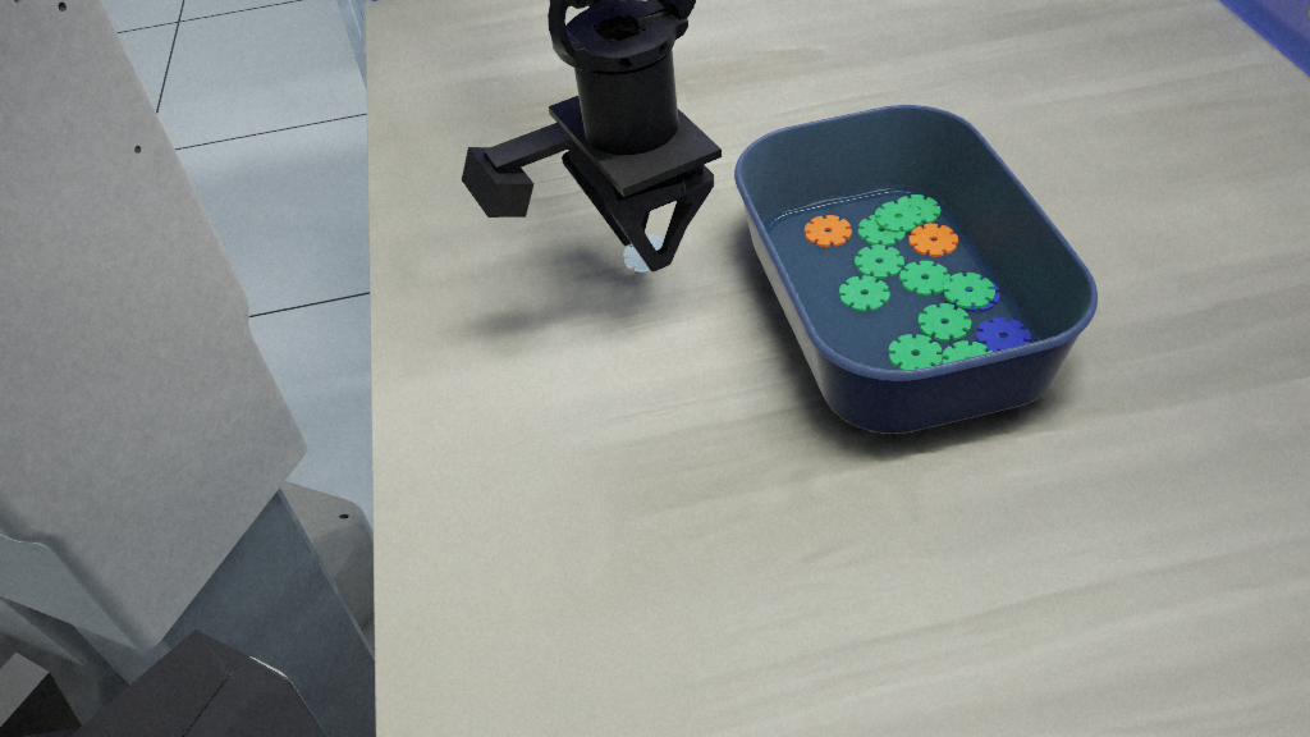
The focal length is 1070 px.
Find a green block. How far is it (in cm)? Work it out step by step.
Position in the image: (914, 270)
Edge pixels: (899, 278), (948, 278)
Size in the image = 948 − 899 = 49 px
Physical size ≈ 3.2 cm
Depth = focal length × physical size / size in the image = 1070 × 3.2 / 49 = 69.9 cm
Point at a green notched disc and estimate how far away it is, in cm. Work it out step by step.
Position in the image: (857, 302)
Edge pixels: (839, 293), (889, 293)
Size in the image = 889 − 839 = 50 px
Physical size ≈ 3.3 cm
Depth = focal length × physical size / size in the image = 1070 × 3.3 / 50 = 70.6 cm
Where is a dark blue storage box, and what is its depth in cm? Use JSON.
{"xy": [860, 165], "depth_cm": 76.5}
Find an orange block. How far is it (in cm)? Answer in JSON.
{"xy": [943, 237], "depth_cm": 73.8}
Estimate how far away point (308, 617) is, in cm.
78.4
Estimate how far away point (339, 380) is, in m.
1.769
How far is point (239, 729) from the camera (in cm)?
15.9
